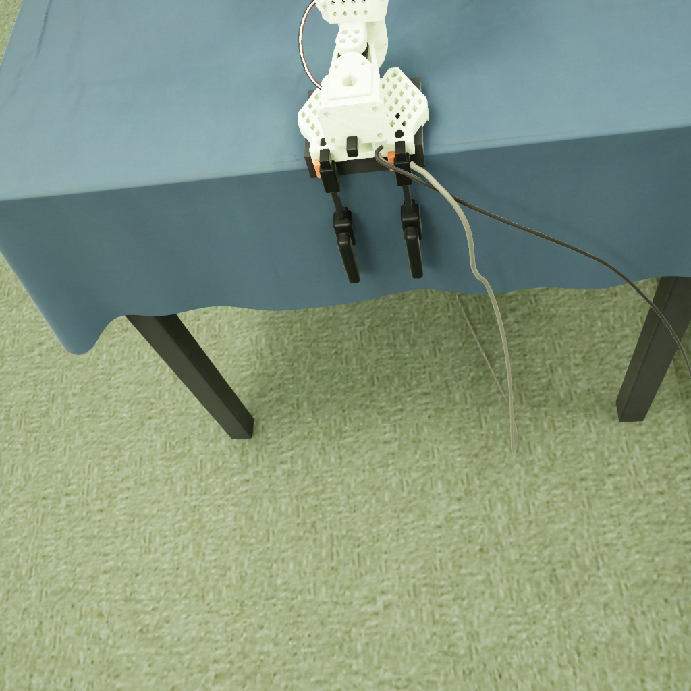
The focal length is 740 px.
Camera-to-clamps at (346, 249) range?
0.677 m
Is pixel (651, 134) or is pixel (43, 127) the farther one from the camera?
pixel (43, 127)
Pixel (131, 454) and the cable at (495, 308): which one is nearer to the camera?
the cable at (495, 308)
Looking at this photo, is pixel (270, 86) or pixel (592, 582) farther from where the picture was taken?
pixel (592, 582)
Determine whether pixel (651, 11) is positioned at a distance of less than 0.4 m from the camera.
no
